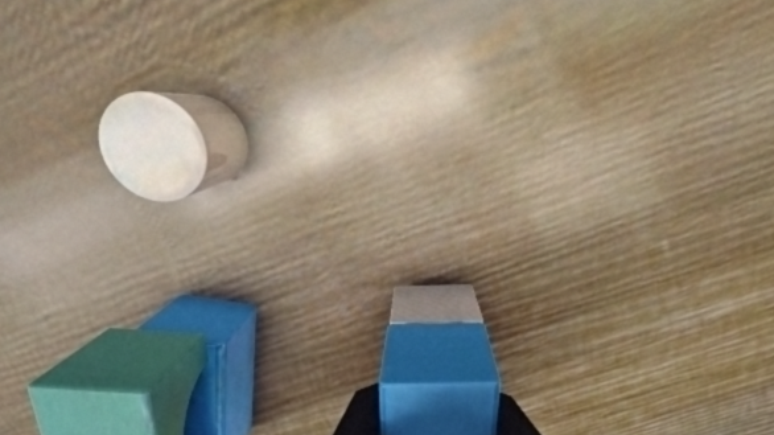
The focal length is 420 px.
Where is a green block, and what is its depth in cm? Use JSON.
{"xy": [106, 417], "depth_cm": 10.6}
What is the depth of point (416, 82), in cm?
13.4
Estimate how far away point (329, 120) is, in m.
0.14
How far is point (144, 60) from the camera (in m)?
0.13
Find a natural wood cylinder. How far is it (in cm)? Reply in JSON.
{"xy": [205, 143], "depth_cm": 11.1}
